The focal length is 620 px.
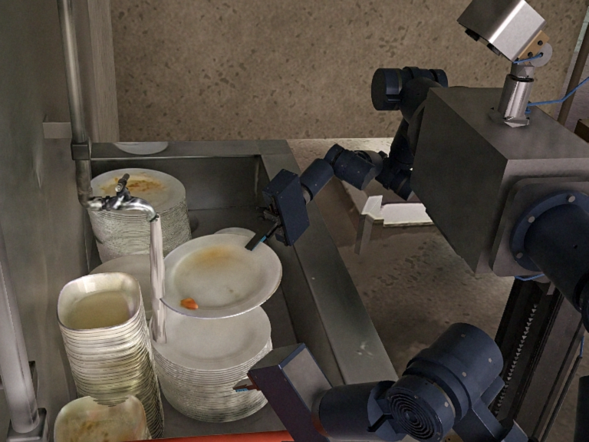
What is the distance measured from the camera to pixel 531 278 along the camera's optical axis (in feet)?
3.698

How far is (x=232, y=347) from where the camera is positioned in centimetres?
126.0

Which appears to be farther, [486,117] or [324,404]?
[486,117]

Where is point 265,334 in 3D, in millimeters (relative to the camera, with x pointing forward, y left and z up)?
(1280, 59, -233)

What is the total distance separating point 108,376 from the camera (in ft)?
3.301

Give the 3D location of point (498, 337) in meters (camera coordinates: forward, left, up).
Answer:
(1.391, -0.457, -0.260)

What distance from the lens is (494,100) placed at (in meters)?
1.092

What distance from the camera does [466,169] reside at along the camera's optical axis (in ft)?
3.281

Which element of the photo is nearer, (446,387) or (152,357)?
(446,387)

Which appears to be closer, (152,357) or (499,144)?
(499,144)

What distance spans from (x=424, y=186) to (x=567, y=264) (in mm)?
382

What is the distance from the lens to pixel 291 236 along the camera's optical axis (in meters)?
1.371

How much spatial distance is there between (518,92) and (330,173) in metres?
0.511

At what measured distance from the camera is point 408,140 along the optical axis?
1211 millimetres

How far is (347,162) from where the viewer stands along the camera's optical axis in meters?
1.393

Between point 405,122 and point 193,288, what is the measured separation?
644 millimetres

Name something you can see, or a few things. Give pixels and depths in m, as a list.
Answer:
- metal tap (125, 201): 1.052 m

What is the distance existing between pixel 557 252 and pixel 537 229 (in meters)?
0.052
